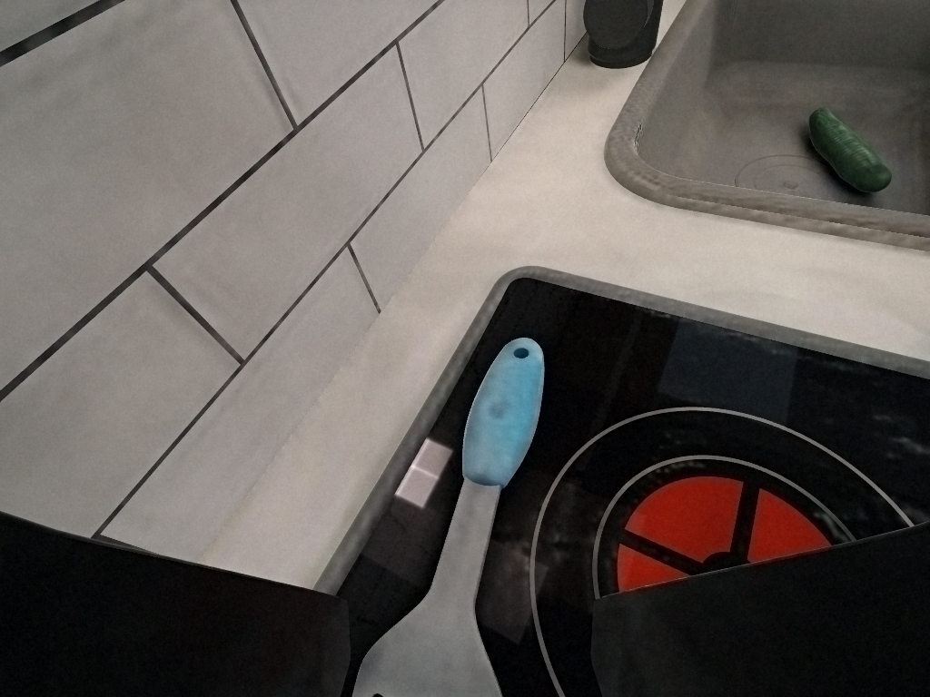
1. How much higher or lower than the tool line is the green vegetable at (x=853, y=161), as seen by the wrist camera?
Move 11.4 cm up.
2. What's the tool-frame vertical offset between the gripper's line and the spatula at (x=504, y=427)?
Approximately 1.5 cm up.
3. How far above or below the gripper's pointing line does pixel (x=737, y=171) sit in the in-hand camera?
Estimate: 11.4 cm up.
4. How far must the jaws travel forward to reach the level of the green vegetable at (x=853, y=161)?
20.8 cm more.
5. The green vegetable at (x=853, y=161) sits on which side of the fingers, left or right?
The answer is right.
6. Which side of the fingers is the spatula at (x=504, y=427) on, and how far over?
About 1.0 cm to the right.
7. Euclidean distance, fingertips → pixel (x=674, y=76)?
I'd put it at 28.2 cm.
